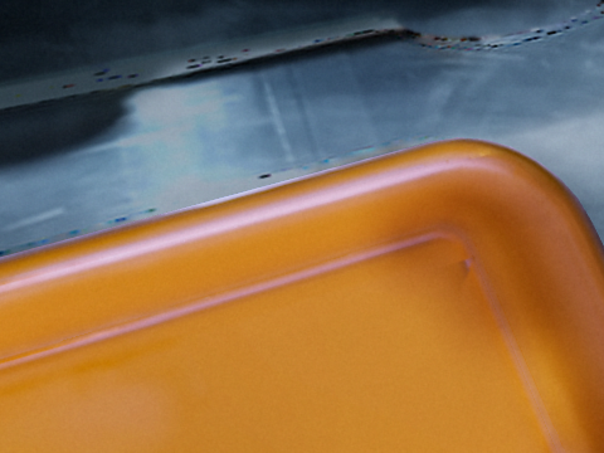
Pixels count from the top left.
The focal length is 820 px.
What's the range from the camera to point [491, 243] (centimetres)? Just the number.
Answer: 26.1
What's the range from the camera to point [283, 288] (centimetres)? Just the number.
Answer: 25.4
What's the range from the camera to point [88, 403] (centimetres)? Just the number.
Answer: 23.5
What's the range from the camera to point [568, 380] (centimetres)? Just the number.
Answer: 24.4
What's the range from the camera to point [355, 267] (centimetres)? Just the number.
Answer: 25.9
